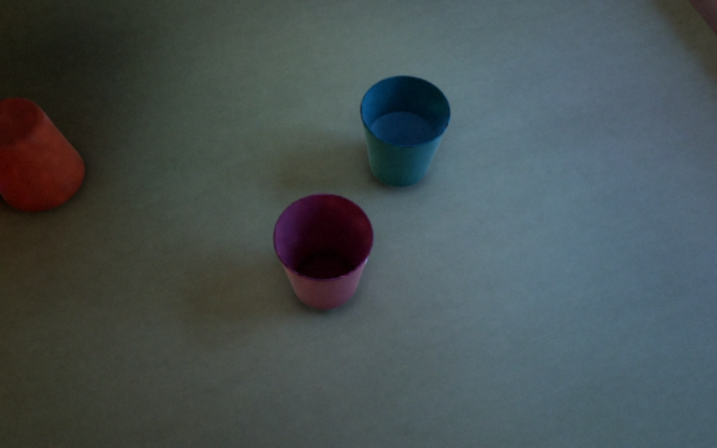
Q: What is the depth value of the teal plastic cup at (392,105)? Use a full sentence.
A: The distance between the camera and the teal plastic cup at (392,105) comes out to 67.3 centimeters.
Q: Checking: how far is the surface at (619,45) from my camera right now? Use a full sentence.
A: The surface at (619,45) appears at a camera distance of 78.1 centimeters.
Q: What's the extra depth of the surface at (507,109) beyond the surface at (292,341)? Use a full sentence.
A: The camera's distance to the surface at (507,109) is greater than its distance to the surface at (292,341) by 12.3 centimeters.
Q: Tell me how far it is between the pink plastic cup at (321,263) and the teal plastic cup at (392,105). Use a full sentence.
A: Between the pink plastic cup at (321,263) and the teal plastic cup at (392,105), the distance is 15.7 centimeters.
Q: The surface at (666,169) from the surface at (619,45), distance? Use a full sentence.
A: The segment joining the surface at (666,169) and the surface at (619,45) has a length of 15.6 centimeters.
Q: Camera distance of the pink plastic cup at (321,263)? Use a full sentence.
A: The pink plastic cup at (321,263) sits 64.4 centimeters from the camera.
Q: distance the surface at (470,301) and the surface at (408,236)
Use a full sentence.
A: A string stretched from the surface at (470,301) to the surface at (408,236) would measure 8.0 centimeters.
